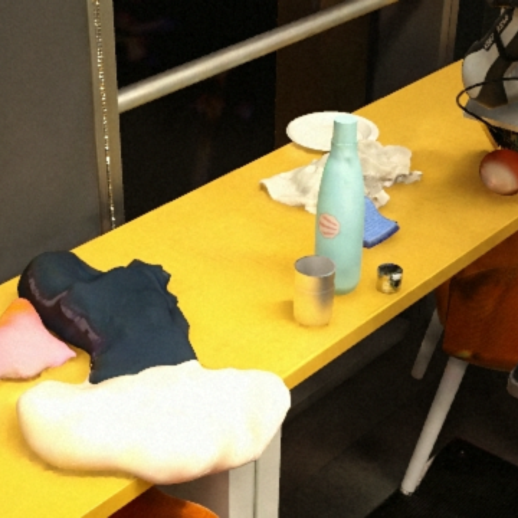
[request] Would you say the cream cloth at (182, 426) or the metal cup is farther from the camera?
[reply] The metal cup
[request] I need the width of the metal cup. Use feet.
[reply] 0.2 ft
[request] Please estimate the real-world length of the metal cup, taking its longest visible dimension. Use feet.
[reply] 0.3 ft
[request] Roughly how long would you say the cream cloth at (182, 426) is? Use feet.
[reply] 1.1 ft
